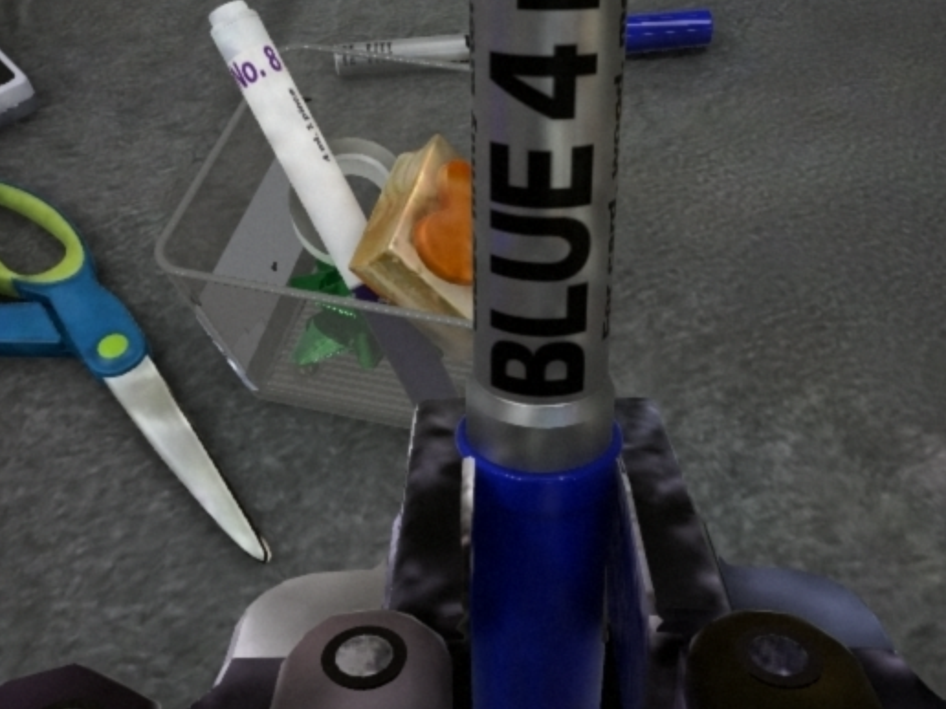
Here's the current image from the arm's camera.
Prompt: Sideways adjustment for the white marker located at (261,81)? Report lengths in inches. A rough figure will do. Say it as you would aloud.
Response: three inches to the left

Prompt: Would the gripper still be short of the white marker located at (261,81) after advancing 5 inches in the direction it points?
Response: yes

